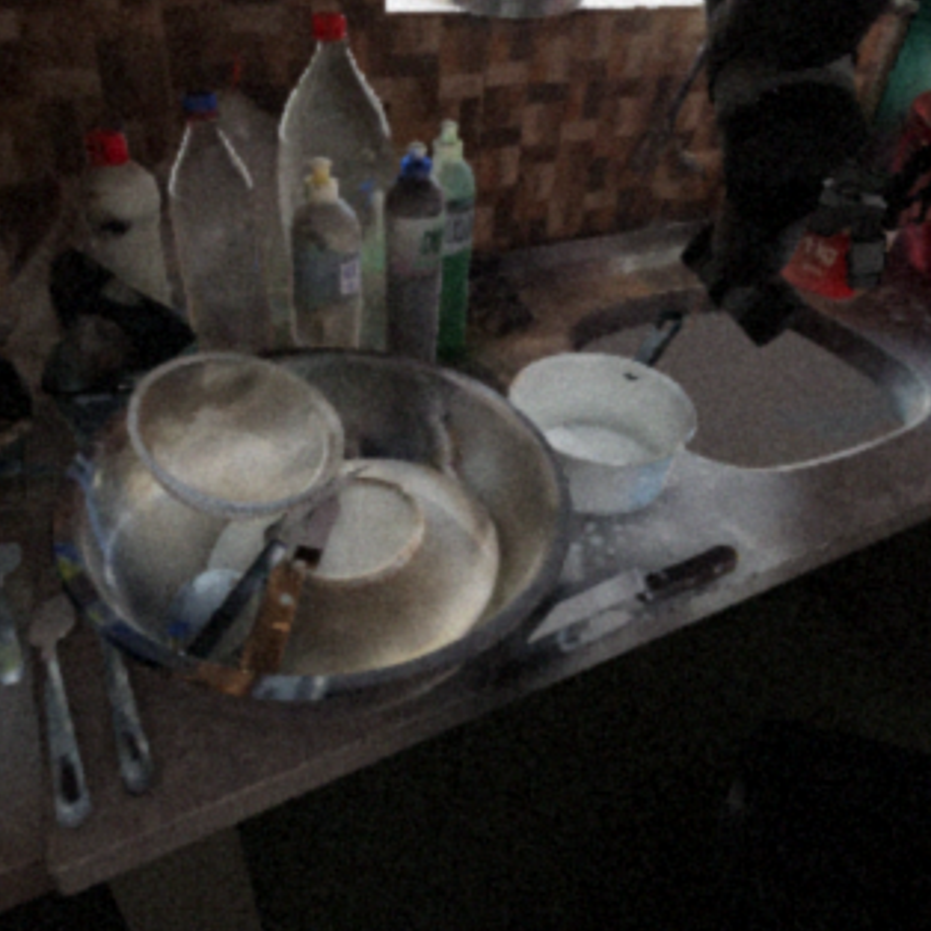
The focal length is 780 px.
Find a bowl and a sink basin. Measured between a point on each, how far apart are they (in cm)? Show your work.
Bowl: at (232, 443), depth: about 63.5 cm
Sink basin: at (816, 324), depth: about 105.0 cm
Difference in the image plane: about 66.6 cm
Depth difference = 105.0 - 63.5 = 41.5 cm
Total distance = sqrt(difference in the image plane^2 + depth difference^2) = sqrt(66.6^2 + 41.5^2) = 78.5 cm
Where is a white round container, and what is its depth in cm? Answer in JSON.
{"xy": [597, 395], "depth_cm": 79.1}
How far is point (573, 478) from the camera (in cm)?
66.2
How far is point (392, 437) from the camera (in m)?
0.714
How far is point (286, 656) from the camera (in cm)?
52.8
